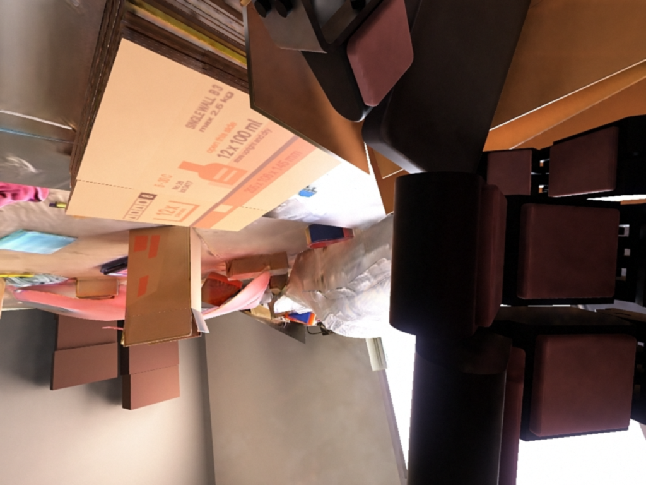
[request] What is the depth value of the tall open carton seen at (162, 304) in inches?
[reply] 30.0 in
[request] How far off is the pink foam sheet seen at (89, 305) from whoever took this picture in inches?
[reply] 47.6 in
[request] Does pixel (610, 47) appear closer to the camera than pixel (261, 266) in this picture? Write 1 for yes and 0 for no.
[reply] 1
